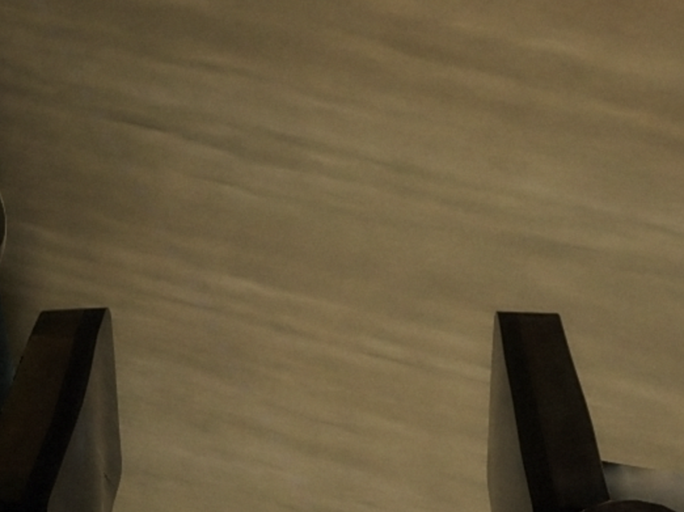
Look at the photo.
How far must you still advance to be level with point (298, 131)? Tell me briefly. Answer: 0.104 m or so.
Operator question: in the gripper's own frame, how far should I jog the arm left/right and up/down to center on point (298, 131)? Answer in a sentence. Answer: It's 0.003 m left and 0.013 m down.
